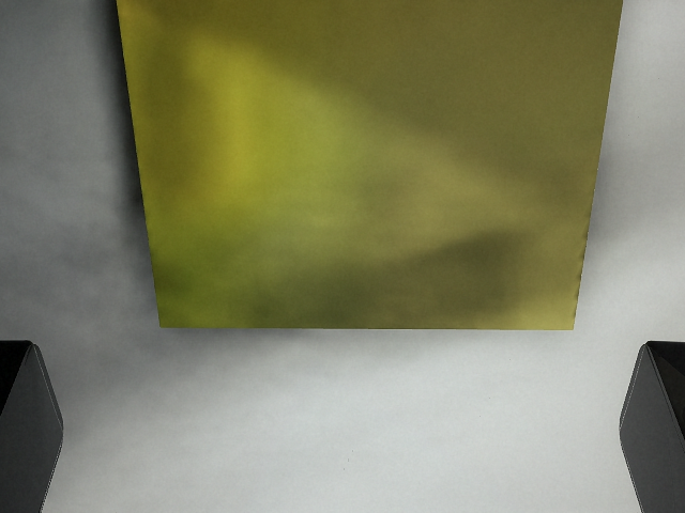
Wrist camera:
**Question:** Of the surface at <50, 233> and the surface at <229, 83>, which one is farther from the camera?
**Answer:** the surface at <50, 233>

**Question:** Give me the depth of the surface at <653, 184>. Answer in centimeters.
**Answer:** around 16.3 cm

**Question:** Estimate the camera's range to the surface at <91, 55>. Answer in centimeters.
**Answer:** around 15.3 cm

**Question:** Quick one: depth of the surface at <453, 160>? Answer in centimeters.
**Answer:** around 14.6 cm

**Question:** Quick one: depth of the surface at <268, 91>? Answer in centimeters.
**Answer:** around 14.1 cm

